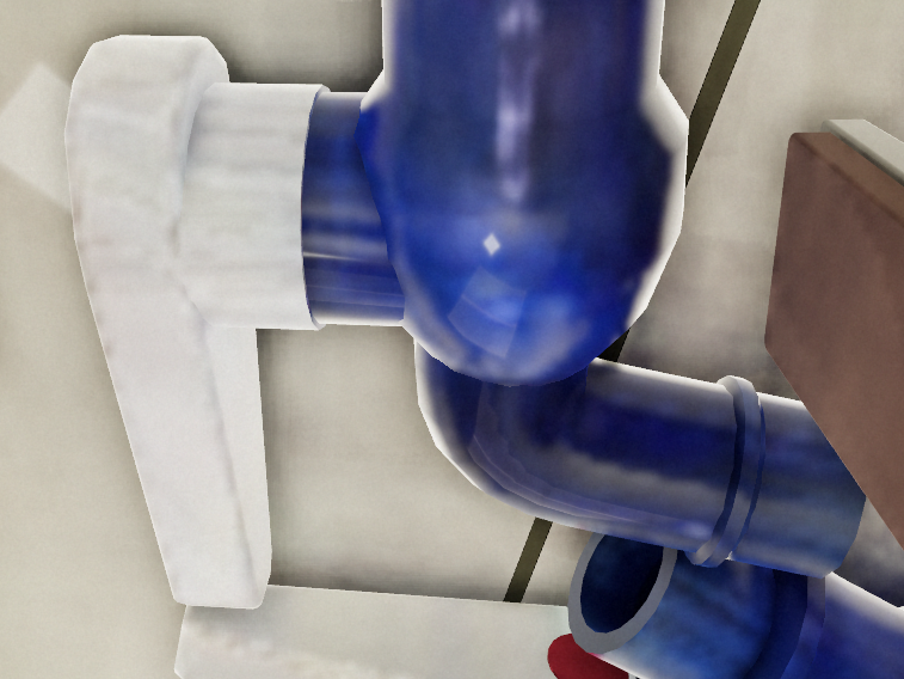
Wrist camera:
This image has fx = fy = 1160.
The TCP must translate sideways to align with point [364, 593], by 0.3 cm to the left.
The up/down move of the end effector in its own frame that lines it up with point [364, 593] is 5.3 cm down.
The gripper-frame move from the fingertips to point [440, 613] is 0.6 cm to the right, 5.5 cm down and 2.2 cm forward.
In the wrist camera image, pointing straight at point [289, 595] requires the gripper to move down.
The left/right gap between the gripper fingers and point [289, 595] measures 1.2 cm to the left.
